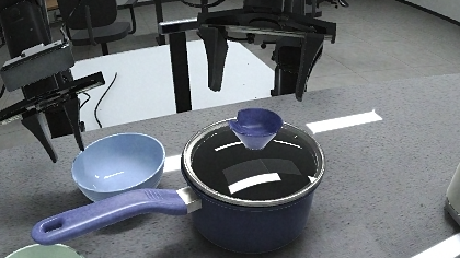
Query: Planning a pinch grasp: is the glass pot lid located at (225, 171) narrower than the 16 inches finger gap? (yes/no)
Result: yes
Query: distance from the dark blue saucepan located at (272, 223) to the glass pot lid located at (225, 171)?
Result: 3.0 inches
Query: Guess how far the dark blue saucepan located at (272, 223) is from the lens.
Result: 13.7 inches
